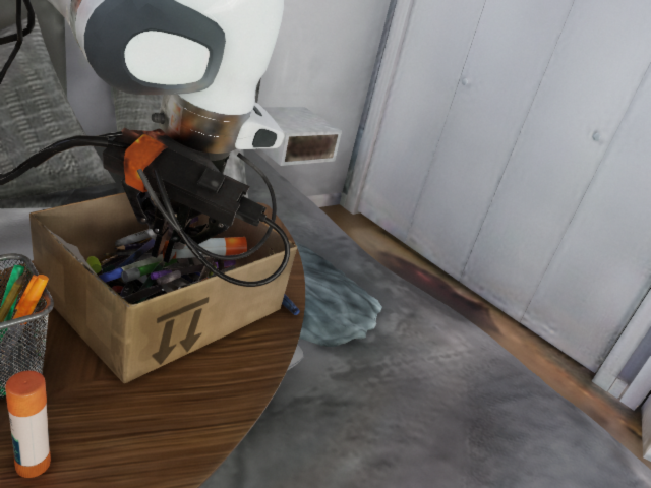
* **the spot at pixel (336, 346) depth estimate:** 141 centimetres
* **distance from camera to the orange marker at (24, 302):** 49 centimetres
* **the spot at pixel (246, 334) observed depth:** 67 centimetres
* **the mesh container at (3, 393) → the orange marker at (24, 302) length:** 11 centimetres
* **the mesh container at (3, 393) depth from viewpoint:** 53 centimetres
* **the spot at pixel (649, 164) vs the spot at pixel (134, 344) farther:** the spot at pixel (649, 164)
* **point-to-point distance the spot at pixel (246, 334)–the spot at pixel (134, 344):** 16 centimetres
